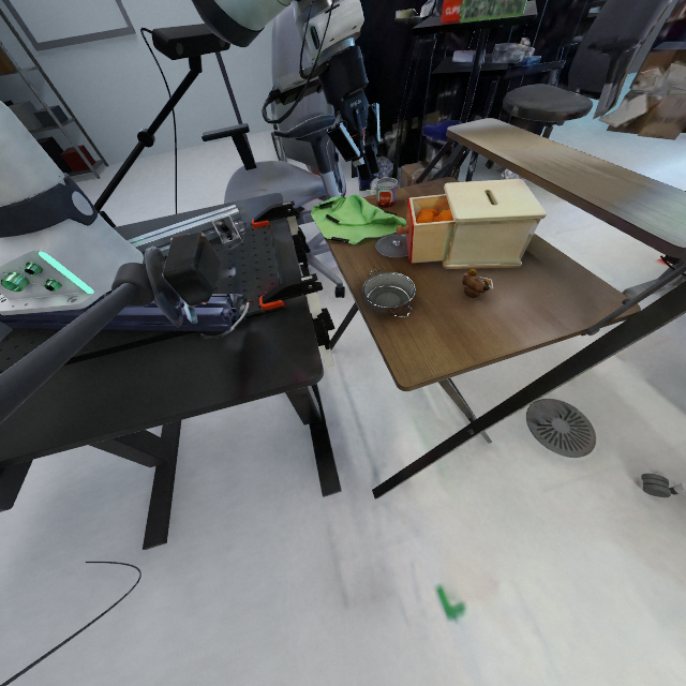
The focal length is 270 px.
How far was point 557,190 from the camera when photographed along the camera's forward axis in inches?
19.45

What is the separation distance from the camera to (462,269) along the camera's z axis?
0.572 m

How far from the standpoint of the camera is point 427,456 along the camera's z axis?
78.1 cm

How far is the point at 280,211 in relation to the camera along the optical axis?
60.0 cm

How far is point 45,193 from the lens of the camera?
354mm

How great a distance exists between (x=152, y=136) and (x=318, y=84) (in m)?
0.505

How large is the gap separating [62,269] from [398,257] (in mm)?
580

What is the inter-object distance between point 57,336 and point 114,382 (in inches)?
11.66

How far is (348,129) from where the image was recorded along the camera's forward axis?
0.473 m

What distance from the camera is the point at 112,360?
42.8cm

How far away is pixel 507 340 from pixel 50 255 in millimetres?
694

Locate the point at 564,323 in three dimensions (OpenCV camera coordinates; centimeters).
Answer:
(37.6, -3.4, 46.3)

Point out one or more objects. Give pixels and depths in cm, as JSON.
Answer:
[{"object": "can", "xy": [388, 198], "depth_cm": 74.4}, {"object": "silver pot", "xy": [396, 292], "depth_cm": 54.9}, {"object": "wooden box", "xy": [478, 230], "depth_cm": 50.9}, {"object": "silver lid", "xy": [388, 242], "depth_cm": 65.0}, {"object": "green cloth", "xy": [376, 222], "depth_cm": 69.6}]

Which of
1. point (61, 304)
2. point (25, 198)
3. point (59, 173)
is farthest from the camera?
point (61, 304)

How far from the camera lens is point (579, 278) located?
1.717 ft

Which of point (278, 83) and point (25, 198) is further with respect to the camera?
point (278, 83)

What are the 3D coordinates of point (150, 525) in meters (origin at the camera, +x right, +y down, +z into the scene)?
(-0.670, 0.636, 0.947)

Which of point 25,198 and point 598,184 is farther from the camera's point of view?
point 598,184
